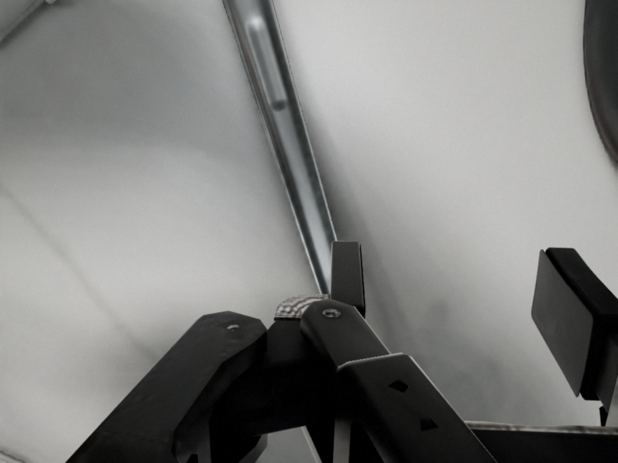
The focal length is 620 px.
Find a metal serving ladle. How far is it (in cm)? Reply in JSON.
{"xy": [302, 170], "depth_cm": 26.9}
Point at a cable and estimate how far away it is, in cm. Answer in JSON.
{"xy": [12, 26], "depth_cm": 27.2}
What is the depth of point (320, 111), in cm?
28.6
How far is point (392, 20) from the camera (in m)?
0.29
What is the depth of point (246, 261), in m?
0.28
